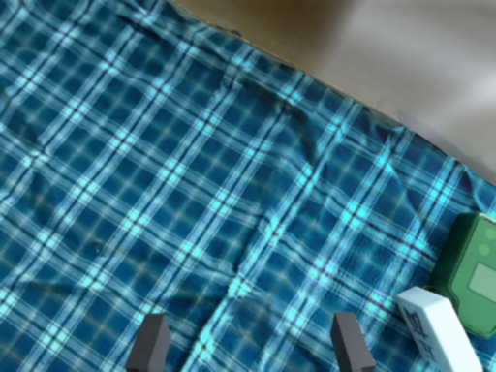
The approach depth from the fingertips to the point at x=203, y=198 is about 3 in.
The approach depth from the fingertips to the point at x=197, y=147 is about 4 in.
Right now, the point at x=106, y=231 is 4 in from the gripper tips.
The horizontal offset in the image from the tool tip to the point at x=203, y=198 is 1 in to the left.
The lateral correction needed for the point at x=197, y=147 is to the left.
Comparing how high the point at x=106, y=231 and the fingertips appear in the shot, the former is higher.
